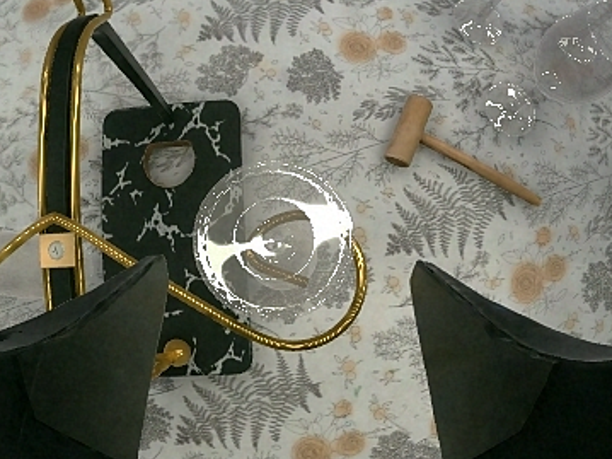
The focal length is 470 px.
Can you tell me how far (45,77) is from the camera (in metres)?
0.172

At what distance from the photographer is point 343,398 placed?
1.453ft

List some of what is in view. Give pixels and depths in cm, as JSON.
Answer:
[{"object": "wooden mallet", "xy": [411, 111], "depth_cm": 44.7}, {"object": "wine glass rack", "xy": [224, 331], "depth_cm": 42.1}]

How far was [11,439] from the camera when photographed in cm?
6.2

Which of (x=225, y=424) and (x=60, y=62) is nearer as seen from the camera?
(x=60, y=62)

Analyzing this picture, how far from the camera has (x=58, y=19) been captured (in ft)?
1.504

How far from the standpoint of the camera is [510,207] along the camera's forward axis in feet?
1.554

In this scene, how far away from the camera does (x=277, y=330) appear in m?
0.445

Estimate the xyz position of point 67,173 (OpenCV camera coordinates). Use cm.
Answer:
(-9.8, -2.3, 17.4)

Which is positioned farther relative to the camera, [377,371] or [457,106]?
[457,106]

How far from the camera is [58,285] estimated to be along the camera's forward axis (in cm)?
17.3

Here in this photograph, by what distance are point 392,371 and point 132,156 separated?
335 mm

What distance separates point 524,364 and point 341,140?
1.331 feet

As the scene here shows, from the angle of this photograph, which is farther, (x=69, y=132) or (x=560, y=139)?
(x=560, y=139)

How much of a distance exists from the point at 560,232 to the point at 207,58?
43.4cm

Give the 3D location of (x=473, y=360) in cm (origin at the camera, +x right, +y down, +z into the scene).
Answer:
(3.9, 3.1, 10.2)

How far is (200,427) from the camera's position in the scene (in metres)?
0.430

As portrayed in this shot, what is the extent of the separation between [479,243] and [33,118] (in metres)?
0.504
